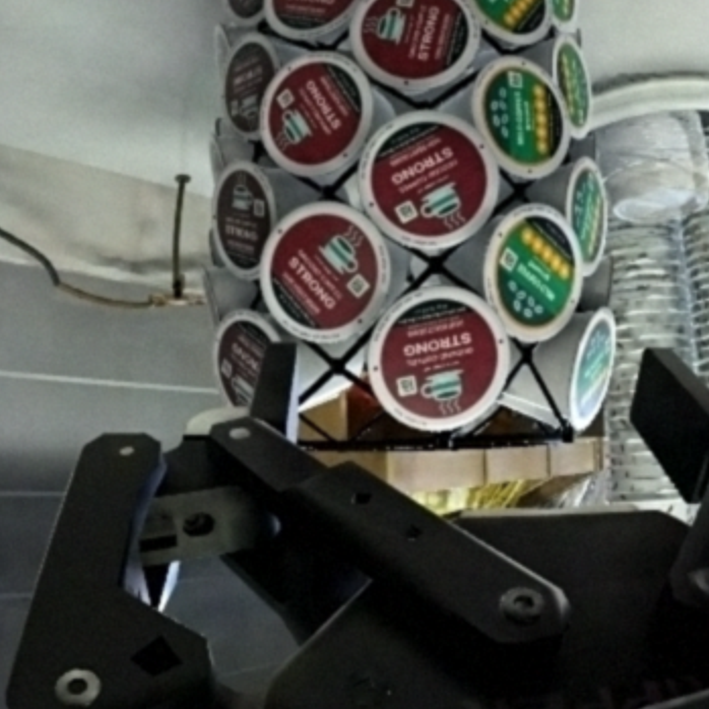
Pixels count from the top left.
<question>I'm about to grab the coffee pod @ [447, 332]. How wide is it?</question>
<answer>Approximately 49 millimetres.</answer>
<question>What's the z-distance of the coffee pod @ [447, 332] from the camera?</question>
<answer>About 225 millimetres.</answer>
